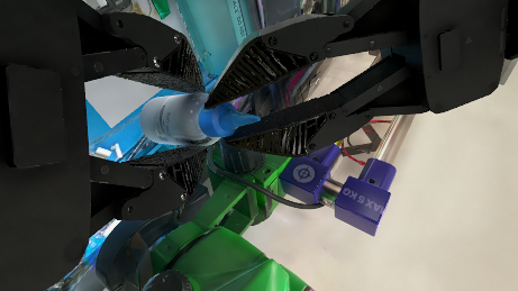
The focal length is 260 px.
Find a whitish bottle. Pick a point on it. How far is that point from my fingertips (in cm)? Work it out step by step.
Where the fingertips would meet: pixel (199, 119), depth: about 20.0 cm
Whitish bottle: pixel (155, 114), depth: about 19.0 cm
Forward = object depth - fingertip depth = 19.0 - 20.0 = -1.0 cm
Right of the fingertips: about -3.0 cm
Down from the fingertips: about -0.3 cm
Distance = sqrt(forward^2 + right^2 + down^2) = sqrt((-1.0)^2 + (-3.0)^2 + (-0.3)^2) = 3.2 cm
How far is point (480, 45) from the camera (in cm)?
14.7
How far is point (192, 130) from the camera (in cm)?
17.2
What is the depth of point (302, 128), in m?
0.18
